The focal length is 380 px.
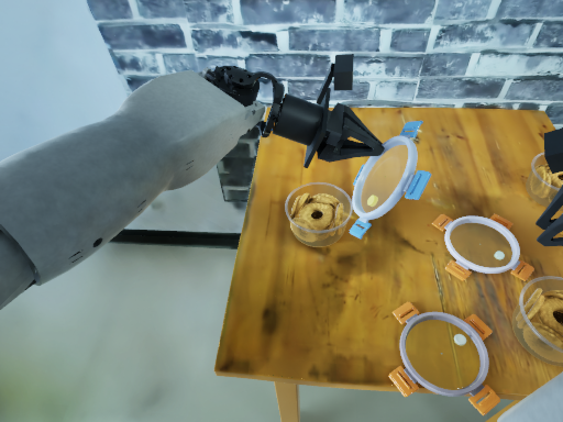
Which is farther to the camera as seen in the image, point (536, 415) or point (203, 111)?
point (203, 111)

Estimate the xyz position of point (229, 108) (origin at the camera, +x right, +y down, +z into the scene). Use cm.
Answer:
(-5.9, -11.7, 43.4)

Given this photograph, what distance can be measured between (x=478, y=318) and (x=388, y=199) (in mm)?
269

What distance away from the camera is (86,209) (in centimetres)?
31.0

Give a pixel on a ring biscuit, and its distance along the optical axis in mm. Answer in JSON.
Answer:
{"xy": [547, 320], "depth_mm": 520}

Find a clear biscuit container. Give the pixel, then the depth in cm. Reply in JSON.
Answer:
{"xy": [549, 350], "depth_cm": 50.3}

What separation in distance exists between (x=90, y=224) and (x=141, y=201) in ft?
0.185

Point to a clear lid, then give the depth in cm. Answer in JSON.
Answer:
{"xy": [373, 200], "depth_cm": 50.3}

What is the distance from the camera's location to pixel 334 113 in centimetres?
51.2

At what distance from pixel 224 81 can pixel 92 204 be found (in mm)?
246

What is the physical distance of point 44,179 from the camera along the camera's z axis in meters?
0.295

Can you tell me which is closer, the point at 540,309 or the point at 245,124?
the point at 245,124

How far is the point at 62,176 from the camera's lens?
303mm

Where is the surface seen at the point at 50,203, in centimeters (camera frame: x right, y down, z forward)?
(-17.6, -0.5, 29.1)

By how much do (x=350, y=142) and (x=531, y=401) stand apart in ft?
1.396

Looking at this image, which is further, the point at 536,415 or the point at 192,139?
the point at 192,139

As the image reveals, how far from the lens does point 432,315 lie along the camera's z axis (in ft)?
1.889

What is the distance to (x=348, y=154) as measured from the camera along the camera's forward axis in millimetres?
535

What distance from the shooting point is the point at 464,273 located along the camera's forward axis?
0.626m

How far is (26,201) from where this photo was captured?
0.930 feet
